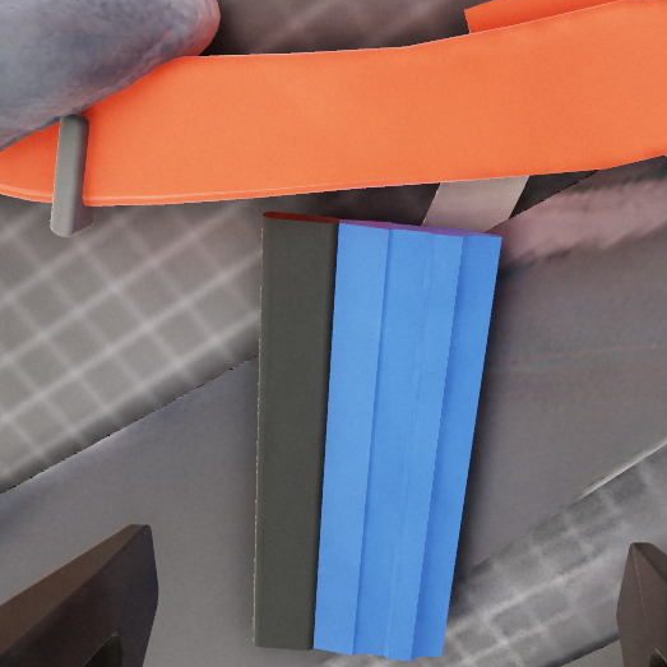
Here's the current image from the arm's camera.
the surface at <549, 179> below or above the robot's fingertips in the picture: Above.
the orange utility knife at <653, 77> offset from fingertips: 3.9 cm to the right, 6.3 cm up and 3.5 cm forward.
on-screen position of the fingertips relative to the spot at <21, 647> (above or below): Above.
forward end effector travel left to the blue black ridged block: 4.3 cm.
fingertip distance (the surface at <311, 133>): 6.7 cm.
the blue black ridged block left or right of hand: Left.
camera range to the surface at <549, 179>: 14.4 cm.
